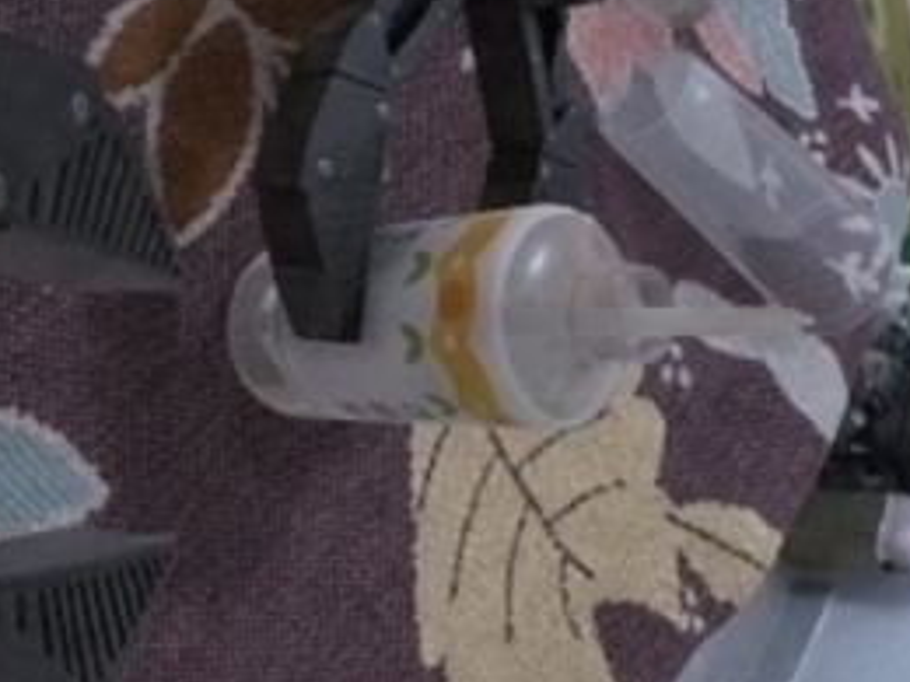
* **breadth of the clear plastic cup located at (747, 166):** 6.7 cm.
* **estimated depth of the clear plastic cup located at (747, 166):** 53.2 cm.
